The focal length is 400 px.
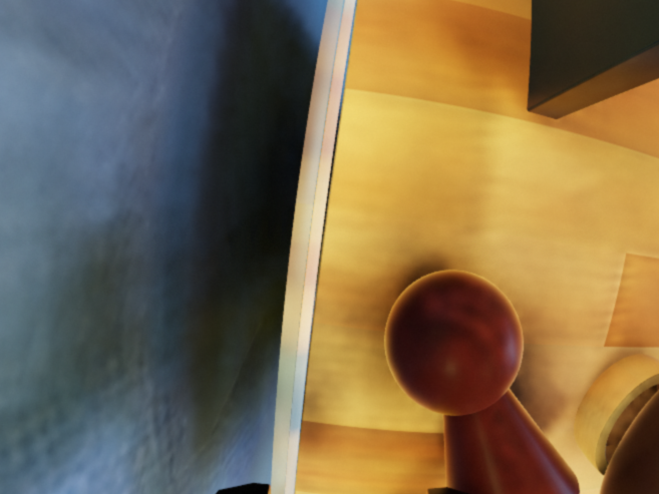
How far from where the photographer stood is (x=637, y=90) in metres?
0.087

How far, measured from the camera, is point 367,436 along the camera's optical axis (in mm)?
107

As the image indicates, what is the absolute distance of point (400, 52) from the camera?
0.091m

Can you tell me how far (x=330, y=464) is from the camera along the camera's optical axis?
0.109 m

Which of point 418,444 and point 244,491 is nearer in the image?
point 244,491

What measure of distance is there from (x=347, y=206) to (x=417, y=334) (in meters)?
0.037

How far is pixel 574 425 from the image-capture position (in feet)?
0.335

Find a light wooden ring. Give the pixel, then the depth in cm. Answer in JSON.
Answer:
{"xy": [596, 405], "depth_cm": 9.3}

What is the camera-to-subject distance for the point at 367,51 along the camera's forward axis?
0.091 metres

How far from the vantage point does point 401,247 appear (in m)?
0.098

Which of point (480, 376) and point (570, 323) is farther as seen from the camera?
point (570, 323)

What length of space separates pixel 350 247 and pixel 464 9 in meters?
0.070

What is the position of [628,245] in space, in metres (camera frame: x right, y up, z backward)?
(0.087, 0.000, -0.094)

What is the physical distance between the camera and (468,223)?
0.096 meters

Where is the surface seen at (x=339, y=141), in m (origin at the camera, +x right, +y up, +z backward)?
(0.002, 0.026, -0.095)

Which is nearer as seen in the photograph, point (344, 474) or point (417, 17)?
point (417, 17)

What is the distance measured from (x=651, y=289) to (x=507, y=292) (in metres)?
0.053
